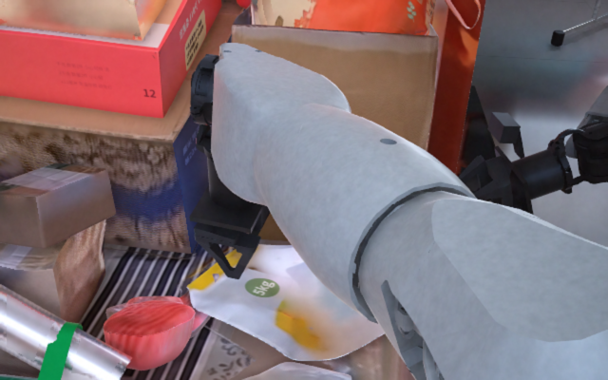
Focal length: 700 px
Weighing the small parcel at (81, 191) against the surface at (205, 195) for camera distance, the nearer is the surface at (205, 195).
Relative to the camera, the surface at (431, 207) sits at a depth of 343 mm.
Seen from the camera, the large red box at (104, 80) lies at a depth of 947 mm.
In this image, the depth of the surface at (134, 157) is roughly 982 mm.
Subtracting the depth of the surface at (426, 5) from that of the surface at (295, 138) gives -551 mm.
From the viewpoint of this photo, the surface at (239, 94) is 523 mm away.
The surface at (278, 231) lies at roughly 1151 mm from the camera.
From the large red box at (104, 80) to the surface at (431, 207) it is 708 mm.
